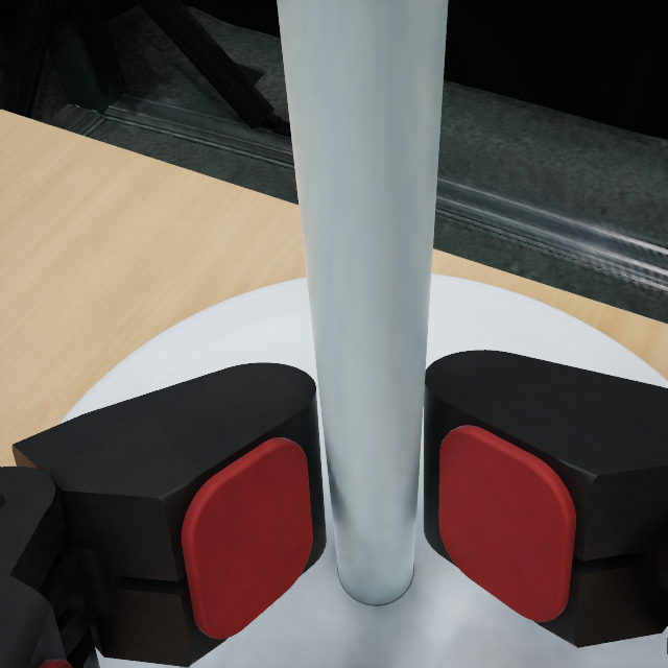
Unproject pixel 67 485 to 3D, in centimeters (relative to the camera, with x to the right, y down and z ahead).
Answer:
(-4.4, 2.5, 12.8)

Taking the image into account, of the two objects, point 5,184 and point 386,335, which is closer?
point 386,335

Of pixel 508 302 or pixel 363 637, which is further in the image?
pixel 508 302

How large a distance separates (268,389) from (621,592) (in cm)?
7.4

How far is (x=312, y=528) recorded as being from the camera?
15.9cm

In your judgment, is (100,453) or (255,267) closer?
(100,453)

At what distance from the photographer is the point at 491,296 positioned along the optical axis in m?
0.254

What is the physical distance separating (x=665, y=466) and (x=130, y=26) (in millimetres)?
1698

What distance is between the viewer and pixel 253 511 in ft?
0.454

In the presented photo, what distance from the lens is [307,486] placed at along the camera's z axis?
150 mm

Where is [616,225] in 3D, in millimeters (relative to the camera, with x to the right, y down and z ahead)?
(414, -159, 1136)

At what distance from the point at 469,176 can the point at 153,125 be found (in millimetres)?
557

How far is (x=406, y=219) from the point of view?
0.332ft

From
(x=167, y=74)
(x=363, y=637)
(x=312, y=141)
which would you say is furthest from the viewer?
(x=167, y=74)

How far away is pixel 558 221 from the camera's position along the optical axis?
114.9 cm

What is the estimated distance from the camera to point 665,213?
1175mm

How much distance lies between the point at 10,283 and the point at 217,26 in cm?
142.7

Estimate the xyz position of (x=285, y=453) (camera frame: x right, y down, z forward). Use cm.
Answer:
(-0.9, 2.2, 14.2)

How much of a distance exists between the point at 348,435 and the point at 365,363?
22mm

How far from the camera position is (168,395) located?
0.154m

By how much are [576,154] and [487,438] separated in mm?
1234

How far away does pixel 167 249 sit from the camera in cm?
31.6

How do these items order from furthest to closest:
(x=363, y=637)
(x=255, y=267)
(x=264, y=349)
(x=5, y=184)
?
1. (x=5, y=184)
2. (x=255, y=267)
3. (x=264, y=349)
4. (x=363, y=637)
